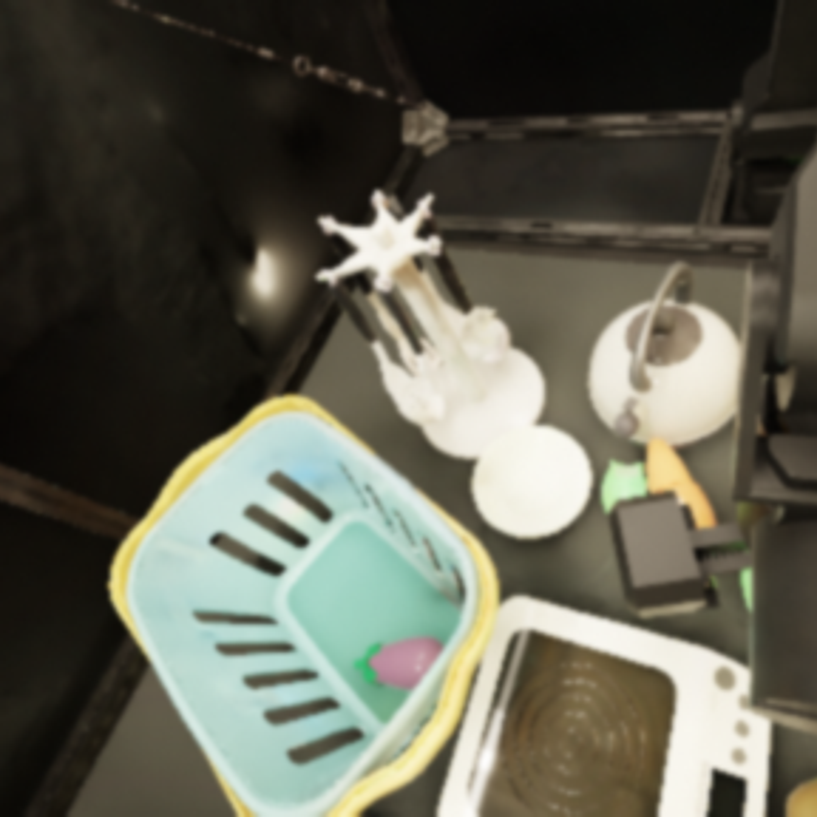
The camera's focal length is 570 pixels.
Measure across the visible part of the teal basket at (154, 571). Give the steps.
Real size ≈ 19.8 cm
Edge pixels: (173, 701), (451, 516)
Apparent size = √((451 − 173)² + (701 − 516)²) = 334 px
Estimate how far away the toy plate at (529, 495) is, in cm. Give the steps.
Real size ≈ 9.8 cm
Edge pixels: (473, 480), (590, 480)
Apparent size = 590 − 473 = 117 px
Depth = focal length × real size ÷ apparent size = 570 × 9.8 ÷ 117 = 47.7 cm
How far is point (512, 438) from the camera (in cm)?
49.4
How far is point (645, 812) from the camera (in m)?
0.33
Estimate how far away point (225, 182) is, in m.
0.52
